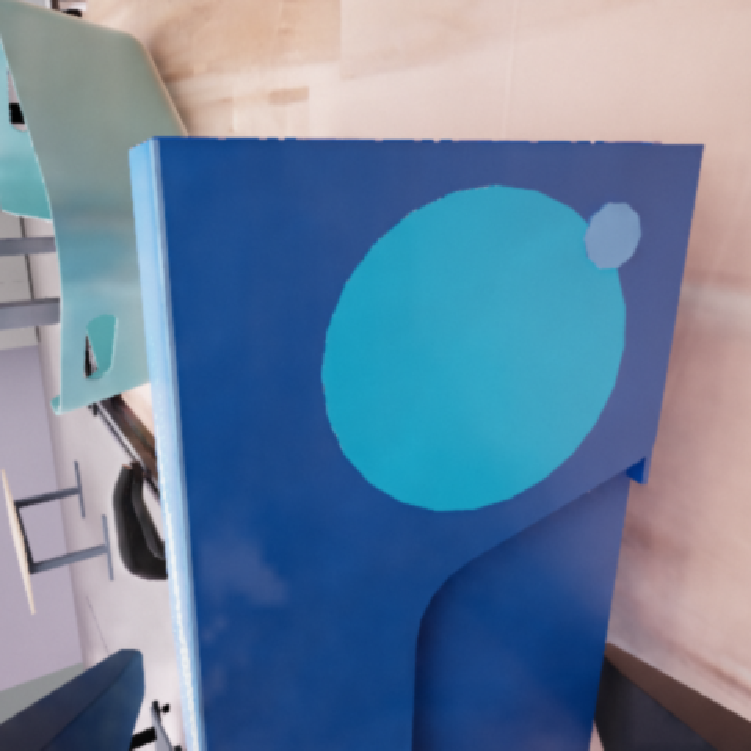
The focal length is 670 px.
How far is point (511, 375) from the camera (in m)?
0.081
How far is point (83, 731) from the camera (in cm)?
9.8
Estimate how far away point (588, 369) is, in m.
0.084
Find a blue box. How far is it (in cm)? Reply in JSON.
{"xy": [403, 486], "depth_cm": 8.1}
